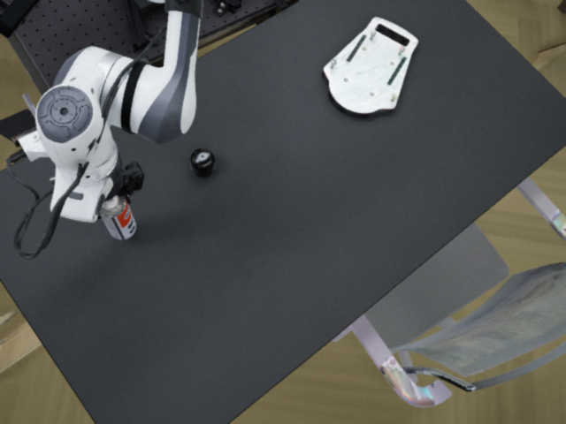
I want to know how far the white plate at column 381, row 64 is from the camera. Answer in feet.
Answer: ~5ft
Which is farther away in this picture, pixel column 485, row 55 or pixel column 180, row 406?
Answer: pixel column 485, row 55
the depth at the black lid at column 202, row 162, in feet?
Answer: ~4ft
